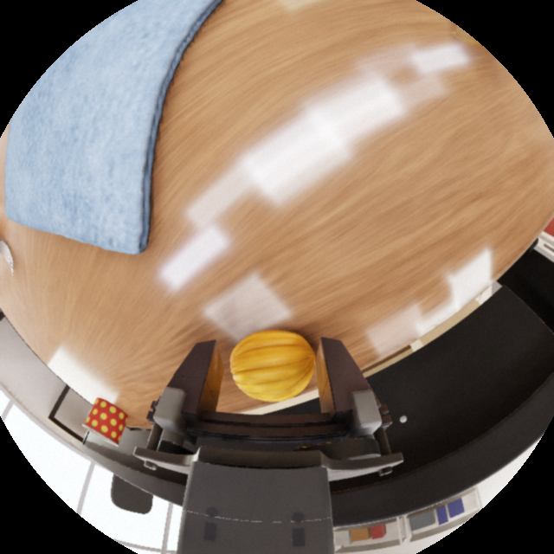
Between point column 183, row 478 and point column 348, row 395, the one closer to the camera is point column 348, row 395.
In camera coordinates, point column 367, row 201 has a depth of 3.2 in.
The range from the camera to point column 165, row 358 is 5.4 in.
Measured from the camera, point column 406, row 300 is 4.2 in away.
The depth of point column 382, row 473 is 1.8 in.
Point column 171, row 390 and point column 382, row 473 sit about 3.3 in from each other.
